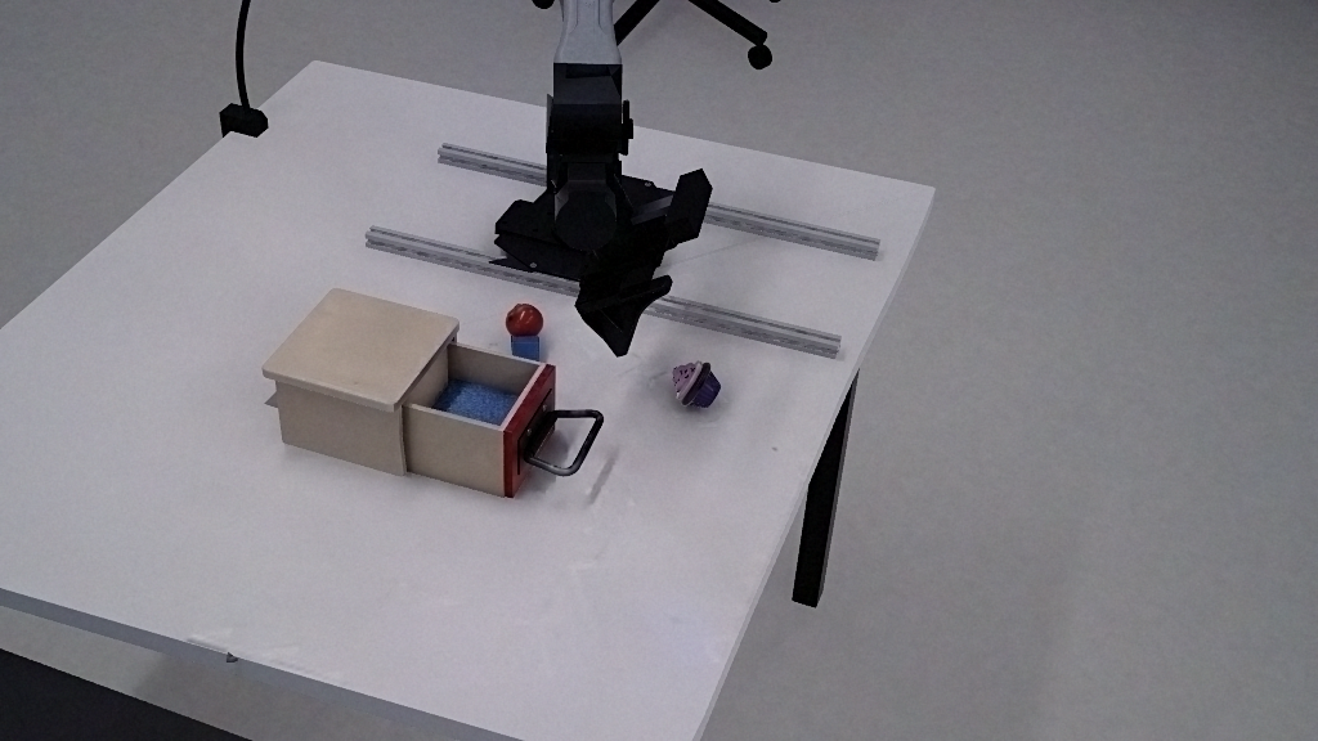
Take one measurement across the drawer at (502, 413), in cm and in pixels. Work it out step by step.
Actual size ≈ 14.3 cm
Edge pixels: (481, 491), (518, 356)
Apparent size = √((518 - 481)² + (491 - 356)²) = 140 px
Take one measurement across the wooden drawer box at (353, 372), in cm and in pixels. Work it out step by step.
Actual size ≈ 17.3 cm
Edge pixels: (329, 456), (375, 297)
Apparent size = √((375 - 329)² + (456 - 297)²) = 166 px
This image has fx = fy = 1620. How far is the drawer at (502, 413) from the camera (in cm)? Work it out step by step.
Depth = focal length × actual size / apparent size = 1620 × 14.3 / 140 = 165.5 cm
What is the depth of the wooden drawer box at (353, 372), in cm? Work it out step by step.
Depth = focal length × actual size / apparent size = 1620 × 17.3 / 166 = 168.8 cm
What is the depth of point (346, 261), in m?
1.92
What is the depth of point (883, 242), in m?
2.00
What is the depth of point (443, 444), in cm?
159.7
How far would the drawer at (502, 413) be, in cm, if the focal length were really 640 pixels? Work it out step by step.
Depth = focal length × actual size / apparent size = 640 × 14.3 / 140 = 65.4 cm
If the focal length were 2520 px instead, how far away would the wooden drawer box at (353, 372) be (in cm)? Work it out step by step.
Depth = focal length × actual size / apparent size = 2520 × 17.3 / 166 = 262.6 cm
